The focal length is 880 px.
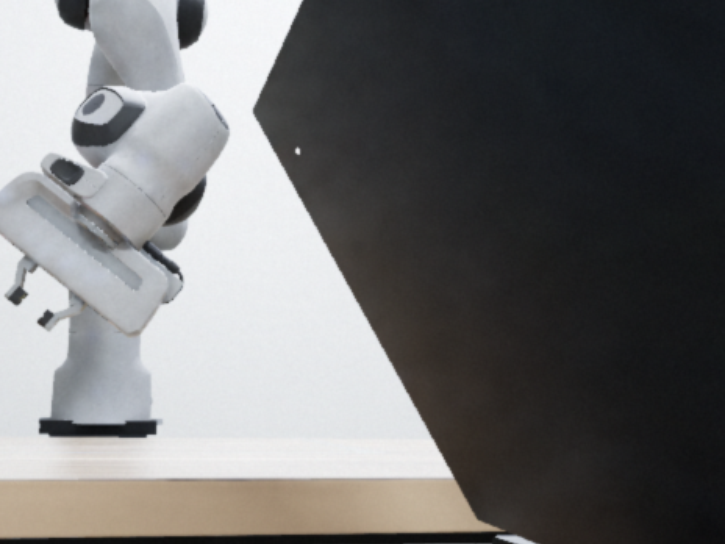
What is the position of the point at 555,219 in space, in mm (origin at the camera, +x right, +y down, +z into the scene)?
(42, -11, 196)

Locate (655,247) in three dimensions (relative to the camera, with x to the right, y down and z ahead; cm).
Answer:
(5.5, -0.4, 17.1)

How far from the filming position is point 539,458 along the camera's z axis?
0.265m

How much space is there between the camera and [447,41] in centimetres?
20.1

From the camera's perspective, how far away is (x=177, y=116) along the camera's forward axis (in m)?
0.913

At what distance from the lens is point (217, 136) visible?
0.935 m

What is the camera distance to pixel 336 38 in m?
0.251

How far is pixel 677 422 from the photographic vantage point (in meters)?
0.192

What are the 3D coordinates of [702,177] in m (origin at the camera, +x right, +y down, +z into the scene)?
(0.057, -0.016, 0.151)

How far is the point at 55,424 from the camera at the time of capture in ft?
4.201

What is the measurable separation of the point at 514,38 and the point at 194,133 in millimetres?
770

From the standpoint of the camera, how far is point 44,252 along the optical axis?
2.899 feet

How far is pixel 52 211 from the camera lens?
2.936 ft
